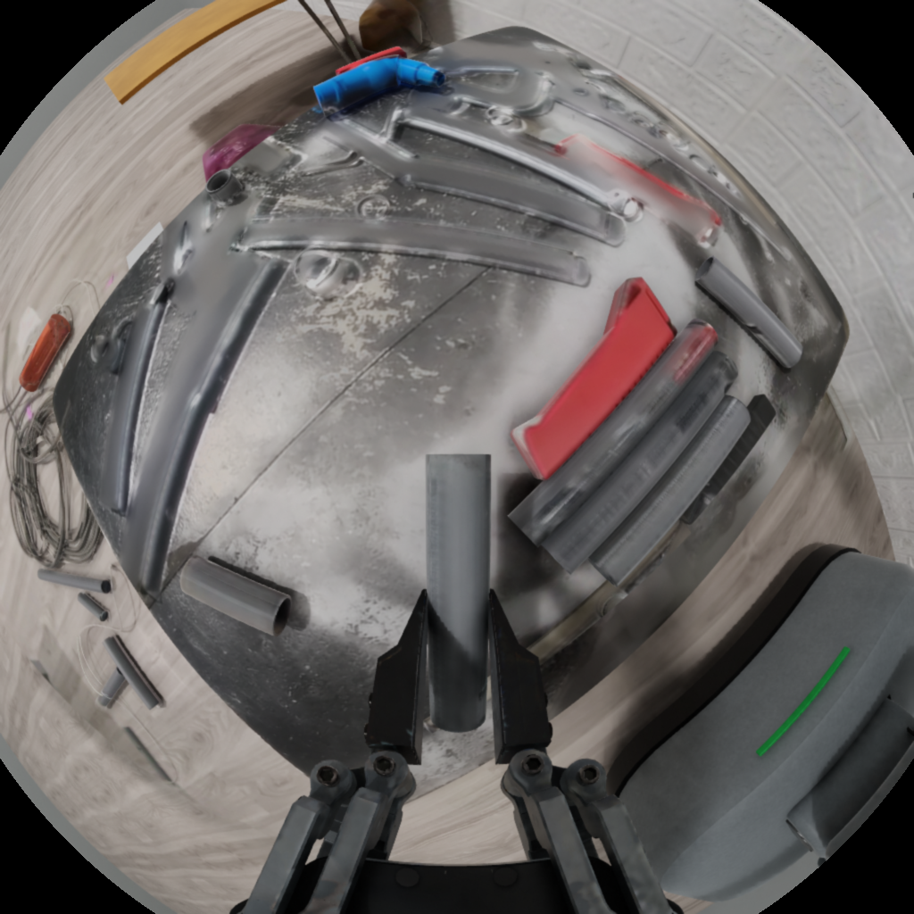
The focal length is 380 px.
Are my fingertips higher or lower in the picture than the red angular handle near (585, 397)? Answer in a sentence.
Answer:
The fingertips are lower in the picture.
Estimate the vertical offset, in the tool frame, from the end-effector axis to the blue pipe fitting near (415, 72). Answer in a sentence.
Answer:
In the gripper frame, the vertical correction needed to align with the blue pipe fitting near (415, 72) is 26.5 centimetres up.
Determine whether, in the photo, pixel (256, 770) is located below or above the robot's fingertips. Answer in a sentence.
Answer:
Pixel (256, 770) appears below the robot's fingertips in the photo.
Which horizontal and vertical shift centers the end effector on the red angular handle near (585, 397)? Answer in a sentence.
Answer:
Depth aside, aligning with the red angular handle near (585, 397) needs a move of 6.1 centimetres right and 4.5 centimetres up.
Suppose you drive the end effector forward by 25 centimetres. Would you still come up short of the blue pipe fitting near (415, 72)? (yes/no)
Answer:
No.
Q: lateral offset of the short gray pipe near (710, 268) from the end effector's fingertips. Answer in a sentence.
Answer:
Seen from the wrist camera, the short gray pipe near (710, 268) is offset from the fingertips by 15.3 centimetres right.
